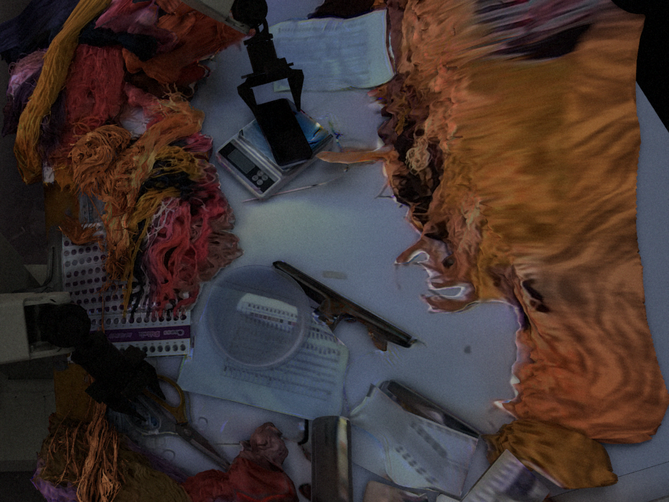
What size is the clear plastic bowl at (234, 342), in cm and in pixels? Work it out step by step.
True size ≈ 20.3 cm
Edge pixels: (218, 279), (295, 356)
Apparent size = √((295 - 218)² + (356 - 279)²) = 109 px
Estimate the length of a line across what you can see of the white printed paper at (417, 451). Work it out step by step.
True size ≈ 22.1 cm
Edge pixels: (352, 411), (465, 481)
Apparent size = √((465 - 352)² + (481 - 411)²) = 133 px
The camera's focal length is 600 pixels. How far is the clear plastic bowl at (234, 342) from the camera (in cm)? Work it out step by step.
Depth = focal length · true size / apparent size = 600 · 20.3 / 109 = 111.7 cm
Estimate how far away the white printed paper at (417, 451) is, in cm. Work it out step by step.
Depth = focal length · true size / apparent size = 600 · 22.1 / 133 = 99.7 cm
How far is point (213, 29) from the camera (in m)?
1.441
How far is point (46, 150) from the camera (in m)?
1.238
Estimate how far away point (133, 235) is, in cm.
117.2
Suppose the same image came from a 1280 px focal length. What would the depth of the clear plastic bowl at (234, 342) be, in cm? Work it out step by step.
Depth = focal length · true size / apparent size = 1280 · 20.3 / 109 = 238.4 cm
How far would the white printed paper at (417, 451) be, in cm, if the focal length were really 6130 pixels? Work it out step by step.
Depth = focal length · true size / apparent size = 6130 · 22.1 / 133 = 1018.6 cm
